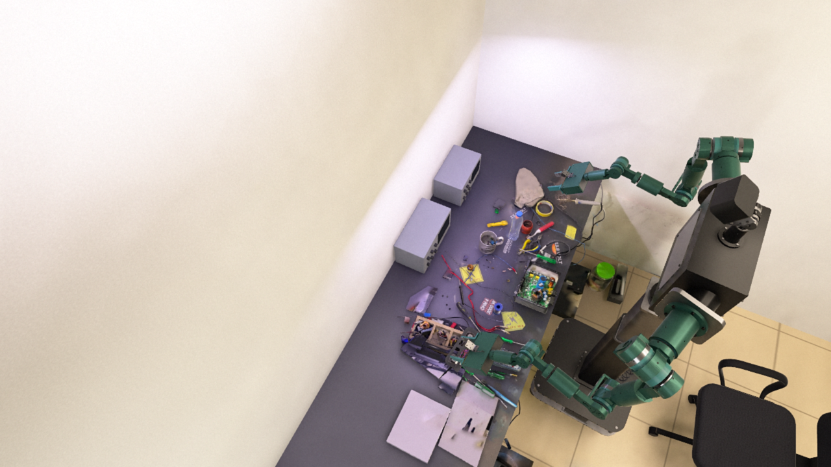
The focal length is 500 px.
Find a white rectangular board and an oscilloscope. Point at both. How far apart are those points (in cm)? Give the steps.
White rectangular board: at (479, 414), depth: about 210.2 cm
Oscilloscope: at (435, 217), depth: about 243.4 cm
Offset across the image: about 85.0 cm
Depth offset = 243.4 - 210.2 = 33.2 cm
Distance = sqrt(offset across the image^2 + depth offset^2) = sqrt(85.0^2 + 33.2^2) = 91.3 cm
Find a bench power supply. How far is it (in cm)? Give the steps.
Location: (459, 179)
Edge pixels: (444, 200), (468, 149)
Span in the image = sqrt((468 - 444)^2 + (200 - 149)^2) = 56 px
Physical span: about 29.5 cm
Depth = focal length * physical span / span in the image = 500 * 29.5 / 56 = 263.4 cm
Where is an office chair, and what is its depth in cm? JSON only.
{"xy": [763, 433], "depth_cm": 236.6}
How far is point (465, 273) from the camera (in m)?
2.452
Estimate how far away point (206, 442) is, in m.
1.425
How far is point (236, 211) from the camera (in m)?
1.143
